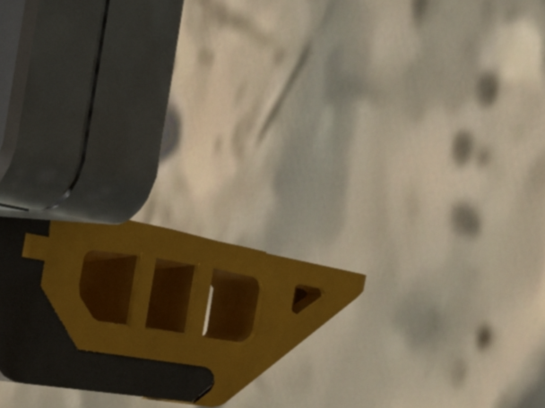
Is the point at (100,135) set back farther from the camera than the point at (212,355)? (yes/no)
No.
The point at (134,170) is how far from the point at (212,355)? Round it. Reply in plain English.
The point at (212,355) and the point at (134,170) are 8 cm apart.
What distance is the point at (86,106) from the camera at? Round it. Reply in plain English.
By my estimate, the point at (86,106) is 32 cm from the camera.
